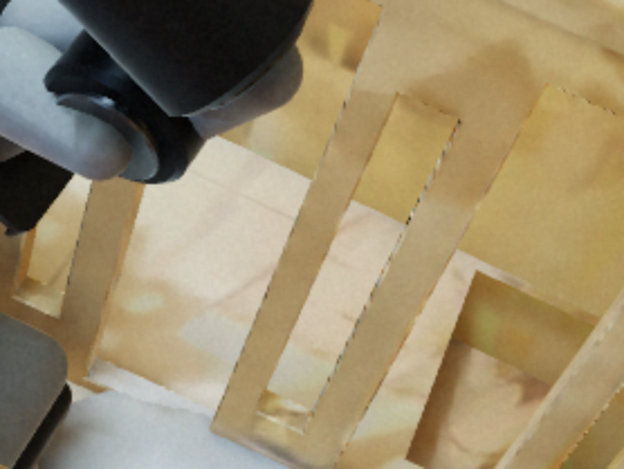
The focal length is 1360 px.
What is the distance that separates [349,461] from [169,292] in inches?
12.97

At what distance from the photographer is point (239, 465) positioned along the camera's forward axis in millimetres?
1647

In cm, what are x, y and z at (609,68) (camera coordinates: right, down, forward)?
(25.1, -14.0, 114.3)

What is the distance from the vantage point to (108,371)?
66.61 inches

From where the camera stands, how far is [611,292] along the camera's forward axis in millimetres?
1981

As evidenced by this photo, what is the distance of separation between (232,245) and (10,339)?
0.507 meters

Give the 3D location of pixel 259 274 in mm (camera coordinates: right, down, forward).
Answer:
(-73, 56, 1888)

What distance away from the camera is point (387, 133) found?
6.326 ft

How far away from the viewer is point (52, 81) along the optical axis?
18.11 inches

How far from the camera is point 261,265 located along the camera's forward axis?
1899mm

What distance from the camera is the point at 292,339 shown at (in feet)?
6.004

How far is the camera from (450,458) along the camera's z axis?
2.001 meters

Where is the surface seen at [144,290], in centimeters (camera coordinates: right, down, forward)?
(-22.2, 7.4, 181.4)

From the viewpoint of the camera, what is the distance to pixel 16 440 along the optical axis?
140.4 cm
